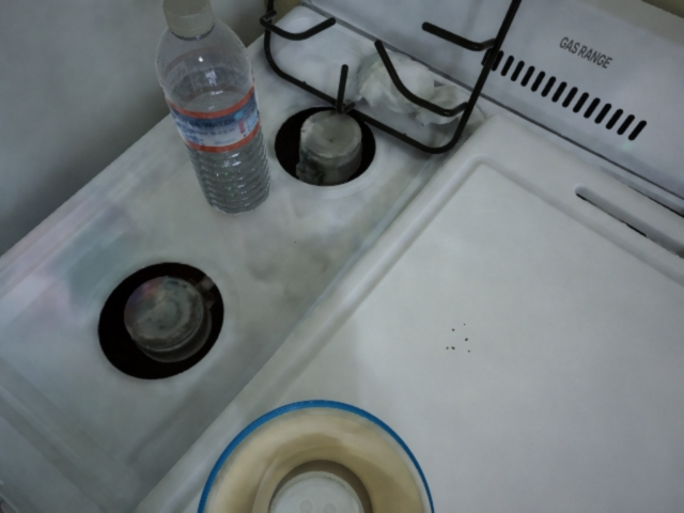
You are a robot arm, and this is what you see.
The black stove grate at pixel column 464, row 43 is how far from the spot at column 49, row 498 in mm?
438 mm.
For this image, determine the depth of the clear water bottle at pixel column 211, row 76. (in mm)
304 mm.
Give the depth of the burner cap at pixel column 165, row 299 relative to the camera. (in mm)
394 mm.
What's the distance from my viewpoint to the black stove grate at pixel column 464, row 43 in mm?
371 mm.
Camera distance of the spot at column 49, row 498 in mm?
319 mm.
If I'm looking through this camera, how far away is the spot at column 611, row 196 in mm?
392 mm.
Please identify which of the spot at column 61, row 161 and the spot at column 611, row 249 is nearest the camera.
The spot at column 611, row 249.
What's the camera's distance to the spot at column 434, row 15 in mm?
472 mm.
